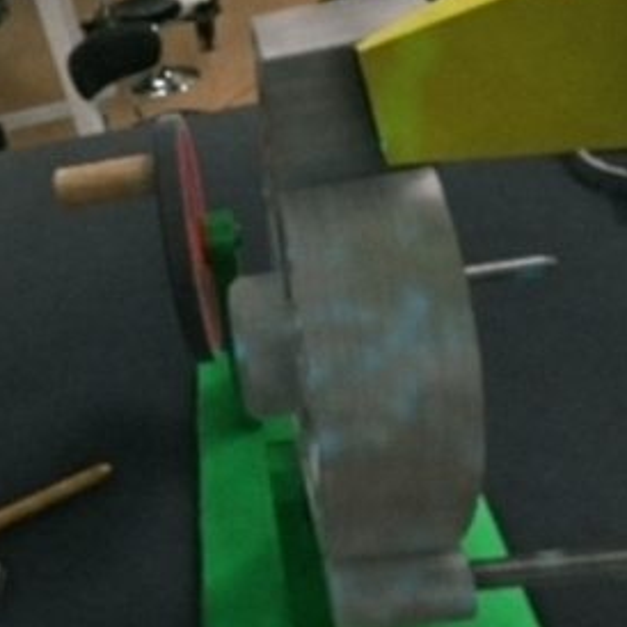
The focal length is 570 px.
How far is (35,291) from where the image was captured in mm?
428

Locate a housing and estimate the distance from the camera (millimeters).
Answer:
(374,364), 90 millimeters

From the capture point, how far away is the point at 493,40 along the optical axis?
7.7 centimetres

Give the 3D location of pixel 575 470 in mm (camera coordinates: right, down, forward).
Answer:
(120, 78, 311)

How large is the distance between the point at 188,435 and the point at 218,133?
402mm

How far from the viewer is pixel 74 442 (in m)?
0.319

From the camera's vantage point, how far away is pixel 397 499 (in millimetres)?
99

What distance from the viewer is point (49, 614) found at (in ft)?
0.806

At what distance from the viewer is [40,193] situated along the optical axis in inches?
21.60

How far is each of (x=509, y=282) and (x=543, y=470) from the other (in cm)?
14.6

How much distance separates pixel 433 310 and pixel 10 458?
0.310 m

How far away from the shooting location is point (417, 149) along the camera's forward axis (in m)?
0.090

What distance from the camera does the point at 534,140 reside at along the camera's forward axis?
86mm

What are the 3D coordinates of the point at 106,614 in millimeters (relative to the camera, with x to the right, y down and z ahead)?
(-100, 142, 247)
